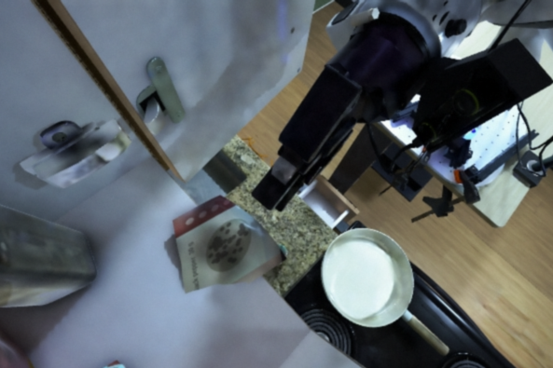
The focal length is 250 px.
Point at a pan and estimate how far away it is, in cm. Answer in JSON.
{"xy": [361, 277], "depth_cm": 80.7}
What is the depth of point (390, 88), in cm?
19.5
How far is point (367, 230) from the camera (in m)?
0.823
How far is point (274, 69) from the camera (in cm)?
32.4
